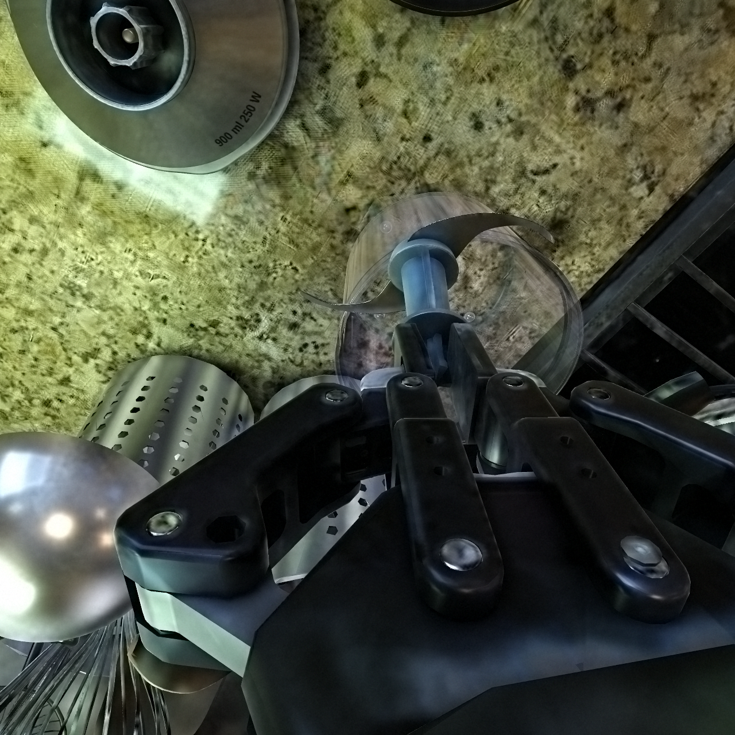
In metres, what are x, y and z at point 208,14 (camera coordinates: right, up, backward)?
(-0.068, 0.151, -0.225)

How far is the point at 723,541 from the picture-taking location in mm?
107

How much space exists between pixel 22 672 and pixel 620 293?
0.428 m

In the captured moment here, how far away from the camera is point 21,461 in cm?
17.4

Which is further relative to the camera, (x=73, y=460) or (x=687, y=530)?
(x=73, y=460)

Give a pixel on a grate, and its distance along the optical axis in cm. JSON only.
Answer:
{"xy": [641, 289], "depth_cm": 37.0}

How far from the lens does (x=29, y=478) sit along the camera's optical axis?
0.171m

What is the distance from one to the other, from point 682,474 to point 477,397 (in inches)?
1.89

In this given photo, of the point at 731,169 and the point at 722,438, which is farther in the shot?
the point at 731,169

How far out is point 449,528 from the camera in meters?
0.076

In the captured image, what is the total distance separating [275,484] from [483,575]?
0.149 ft

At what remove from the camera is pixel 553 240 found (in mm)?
206

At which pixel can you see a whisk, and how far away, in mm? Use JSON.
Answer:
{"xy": [107, 634], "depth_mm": 262}

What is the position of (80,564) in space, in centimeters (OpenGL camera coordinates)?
(-9.4, -6.4, -17.2)

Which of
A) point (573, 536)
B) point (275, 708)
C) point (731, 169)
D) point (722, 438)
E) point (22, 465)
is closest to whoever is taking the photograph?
point (275, 708)

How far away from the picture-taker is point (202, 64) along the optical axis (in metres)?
0.232

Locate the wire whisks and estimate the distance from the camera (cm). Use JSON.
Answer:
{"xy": [61, 657], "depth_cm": 28.2}

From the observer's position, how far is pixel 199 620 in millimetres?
78

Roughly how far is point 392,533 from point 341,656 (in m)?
0.022

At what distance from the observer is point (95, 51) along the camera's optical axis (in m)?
0.239
